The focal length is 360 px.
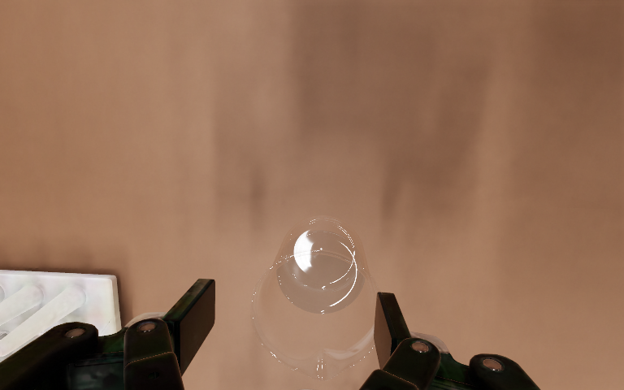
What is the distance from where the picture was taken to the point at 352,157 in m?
0.21

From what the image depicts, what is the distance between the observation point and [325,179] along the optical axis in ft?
0.70

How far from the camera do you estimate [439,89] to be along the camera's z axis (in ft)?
0.65

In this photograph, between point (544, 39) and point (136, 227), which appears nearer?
point (544, 39)

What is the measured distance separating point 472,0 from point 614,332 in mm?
218

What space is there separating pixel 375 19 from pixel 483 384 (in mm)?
177

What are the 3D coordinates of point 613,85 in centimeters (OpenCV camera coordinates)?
(16.4, -5.9, 19.3)

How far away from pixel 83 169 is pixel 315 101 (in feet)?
0.49

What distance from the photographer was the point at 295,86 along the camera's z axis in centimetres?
20.3

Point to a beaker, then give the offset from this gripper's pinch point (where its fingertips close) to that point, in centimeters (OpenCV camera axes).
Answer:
(332, 317), offset (1.8, 1.8, 3.0)

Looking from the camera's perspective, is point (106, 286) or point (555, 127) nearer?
point (555, 127)

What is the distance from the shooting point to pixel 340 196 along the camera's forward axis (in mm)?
214

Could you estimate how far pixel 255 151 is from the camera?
0.21 meters

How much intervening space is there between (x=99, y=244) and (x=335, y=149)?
0.16m

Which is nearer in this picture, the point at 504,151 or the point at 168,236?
the point at 504,151

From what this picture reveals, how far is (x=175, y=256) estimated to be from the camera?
228 mm

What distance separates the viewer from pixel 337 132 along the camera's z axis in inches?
8.14

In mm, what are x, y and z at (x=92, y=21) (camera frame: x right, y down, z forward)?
(-126, -99, 203)
